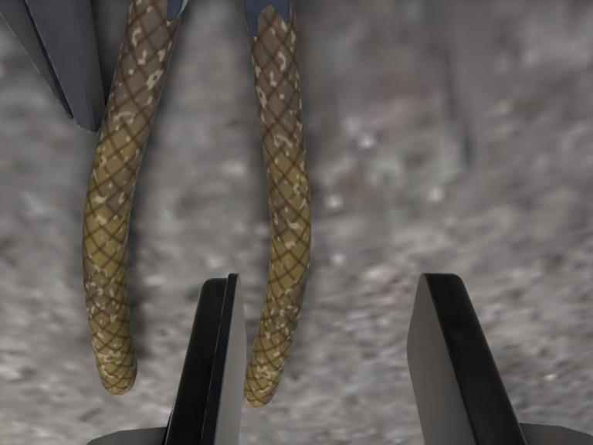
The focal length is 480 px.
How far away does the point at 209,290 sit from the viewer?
7.6 cm

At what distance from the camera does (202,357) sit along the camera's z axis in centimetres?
6.5

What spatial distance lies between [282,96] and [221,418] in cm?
5.7

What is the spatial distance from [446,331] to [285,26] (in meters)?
0.056

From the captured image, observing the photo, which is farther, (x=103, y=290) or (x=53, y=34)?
(x=103, y=290)

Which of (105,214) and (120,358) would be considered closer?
(105,214)

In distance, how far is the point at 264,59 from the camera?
8.6 cm

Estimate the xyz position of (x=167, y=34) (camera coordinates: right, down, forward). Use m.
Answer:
(-0.022, -0.033, 0.085)

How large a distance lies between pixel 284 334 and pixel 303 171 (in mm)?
49

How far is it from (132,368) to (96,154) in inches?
2.82

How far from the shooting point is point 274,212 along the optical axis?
107 millimetres

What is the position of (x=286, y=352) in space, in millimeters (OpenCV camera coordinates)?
(-3, 36, 135)

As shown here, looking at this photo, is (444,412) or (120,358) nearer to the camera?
(444,412)

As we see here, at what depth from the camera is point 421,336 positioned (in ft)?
0.261

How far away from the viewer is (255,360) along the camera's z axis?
0.137 meters

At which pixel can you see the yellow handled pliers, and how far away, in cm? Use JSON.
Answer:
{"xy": [110, 238], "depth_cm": 10.9}

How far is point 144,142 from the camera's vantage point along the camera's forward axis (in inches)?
3.90

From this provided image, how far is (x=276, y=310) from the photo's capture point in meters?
0.123
